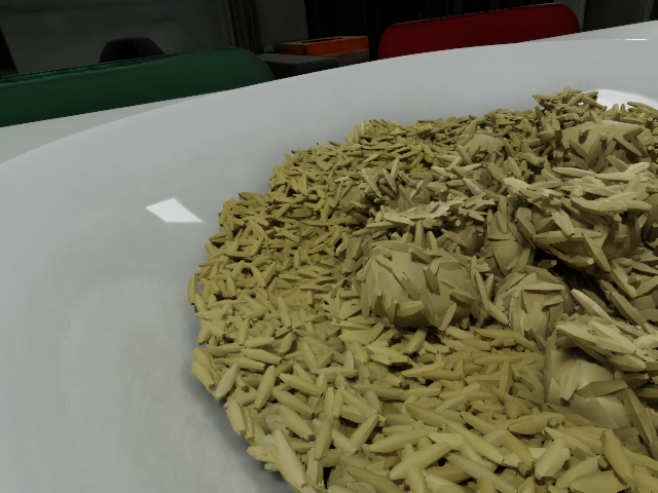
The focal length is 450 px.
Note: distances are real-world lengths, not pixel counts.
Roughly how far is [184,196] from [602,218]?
8.3cm

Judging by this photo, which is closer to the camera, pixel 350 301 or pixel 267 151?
pixel 350 301

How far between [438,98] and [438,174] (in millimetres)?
73

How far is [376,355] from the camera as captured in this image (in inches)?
2.56

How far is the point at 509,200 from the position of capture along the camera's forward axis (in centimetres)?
7.5

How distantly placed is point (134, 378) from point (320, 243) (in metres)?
0.06

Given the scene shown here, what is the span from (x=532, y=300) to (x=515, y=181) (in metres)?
0.02

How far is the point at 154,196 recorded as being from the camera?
0.10 meters

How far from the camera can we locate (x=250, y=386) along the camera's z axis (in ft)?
0.19

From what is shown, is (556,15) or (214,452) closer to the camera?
(214,452)

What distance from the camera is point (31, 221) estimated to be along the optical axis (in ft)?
0.23

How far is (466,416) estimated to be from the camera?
0.161 ft

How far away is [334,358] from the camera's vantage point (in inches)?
2.76

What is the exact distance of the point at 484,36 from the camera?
772 millimetres

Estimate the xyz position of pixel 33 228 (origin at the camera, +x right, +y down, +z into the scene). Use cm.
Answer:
(-4.6, -0.3, 7.0)

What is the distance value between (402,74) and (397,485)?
0.15 meters

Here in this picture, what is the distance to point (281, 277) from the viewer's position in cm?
9.1

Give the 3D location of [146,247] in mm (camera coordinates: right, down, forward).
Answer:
(-35, 0, 85)

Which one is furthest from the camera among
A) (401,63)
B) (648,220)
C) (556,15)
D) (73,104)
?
(556,15)

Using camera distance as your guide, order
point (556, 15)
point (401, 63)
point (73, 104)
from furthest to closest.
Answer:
1. point (556, 15)
2. point (73, 104)
3. point (401, 63)

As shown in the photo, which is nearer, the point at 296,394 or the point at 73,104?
the point at 296,394

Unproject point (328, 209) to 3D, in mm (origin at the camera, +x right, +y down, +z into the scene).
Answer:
(0, -9, 112)

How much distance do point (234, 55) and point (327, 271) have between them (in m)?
0.53
